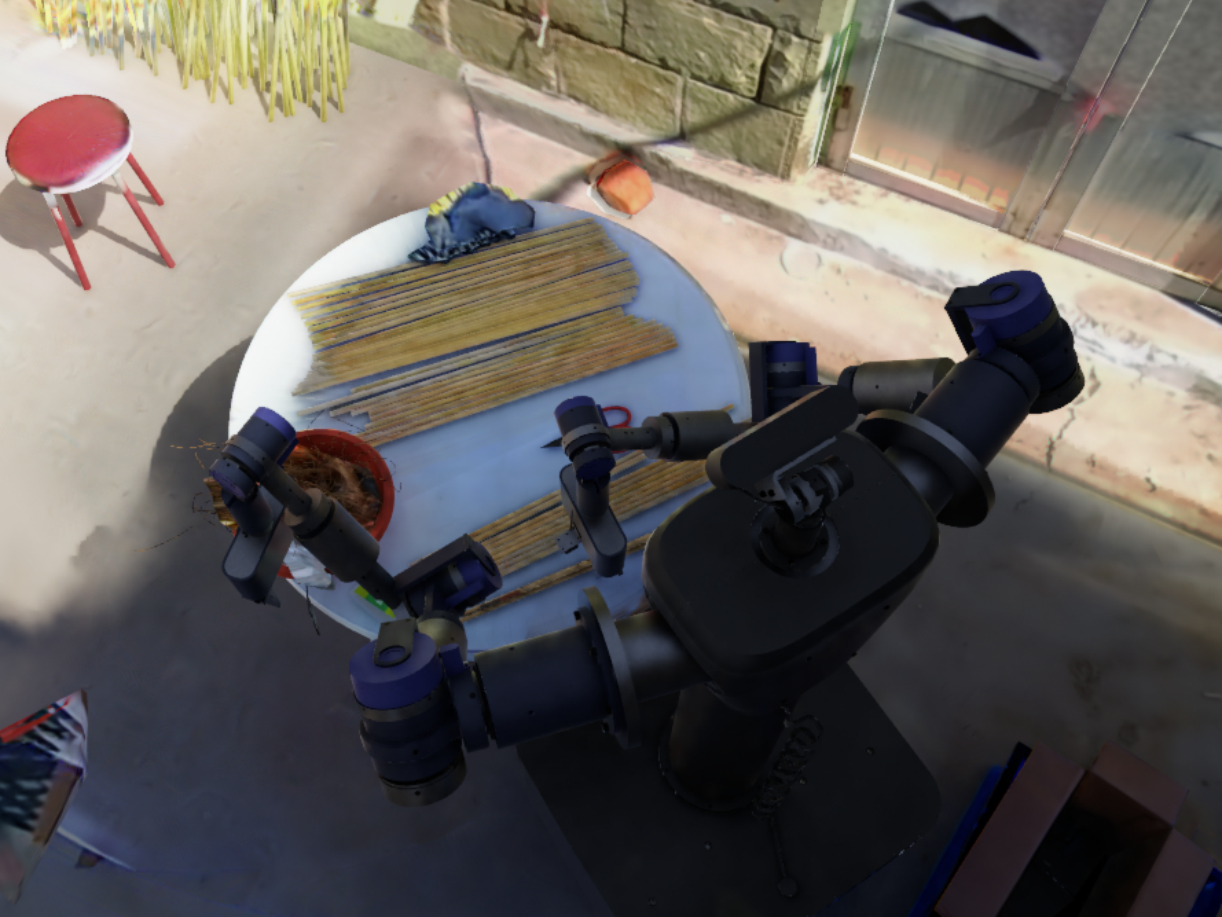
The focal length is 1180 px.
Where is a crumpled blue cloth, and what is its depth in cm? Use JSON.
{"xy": [477, 208], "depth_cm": 219.6}
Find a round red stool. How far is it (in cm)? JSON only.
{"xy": [80, 125], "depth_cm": 284.2}
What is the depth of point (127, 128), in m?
2.83
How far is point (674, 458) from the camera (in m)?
1.66
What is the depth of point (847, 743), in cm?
200.5
